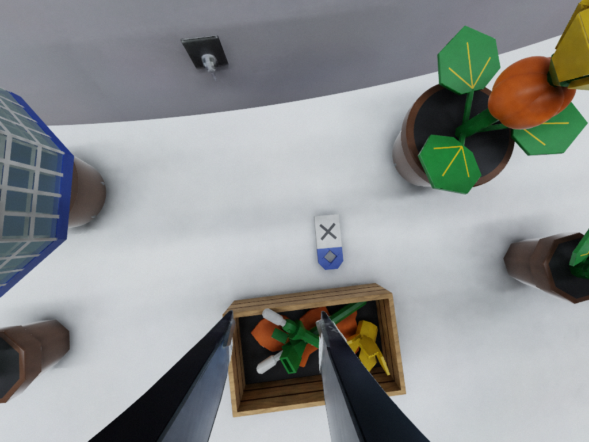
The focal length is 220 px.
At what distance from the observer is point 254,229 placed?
0.217 meters

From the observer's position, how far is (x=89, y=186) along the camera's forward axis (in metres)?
0.193

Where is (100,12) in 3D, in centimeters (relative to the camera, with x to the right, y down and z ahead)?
(-37.1, -39.9, 42.6)

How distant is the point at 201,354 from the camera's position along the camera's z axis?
0.076 m

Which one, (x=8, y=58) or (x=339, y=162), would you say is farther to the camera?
(x=8, y=58)

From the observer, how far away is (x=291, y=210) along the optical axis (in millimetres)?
219

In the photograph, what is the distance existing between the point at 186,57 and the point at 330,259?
0.635 meters

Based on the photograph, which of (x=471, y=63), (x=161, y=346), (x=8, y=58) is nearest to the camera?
(x=471, y=63)

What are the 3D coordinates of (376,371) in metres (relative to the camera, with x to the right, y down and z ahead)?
(0.074, 0.136, 0.202)

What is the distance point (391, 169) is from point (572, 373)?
262mm

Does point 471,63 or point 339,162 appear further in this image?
point 339,162

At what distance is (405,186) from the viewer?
8.72 inches

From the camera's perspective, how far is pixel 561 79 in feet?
0.327

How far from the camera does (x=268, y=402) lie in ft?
0.590

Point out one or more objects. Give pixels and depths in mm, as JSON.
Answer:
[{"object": "small potted plant", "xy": [558, 260], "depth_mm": 178}, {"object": "flower stem", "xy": [290, 358], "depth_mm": 173}, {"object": "tag", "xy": [323, 237], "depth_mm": 213}, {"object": "pumpkin plant", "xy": [536, 103], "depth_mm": 114}]

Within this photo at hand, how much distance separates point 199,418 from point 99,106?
0.940 metres

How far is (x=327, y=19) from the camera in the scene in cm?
50.7

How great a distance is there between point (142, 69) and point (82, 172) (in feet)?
1.838
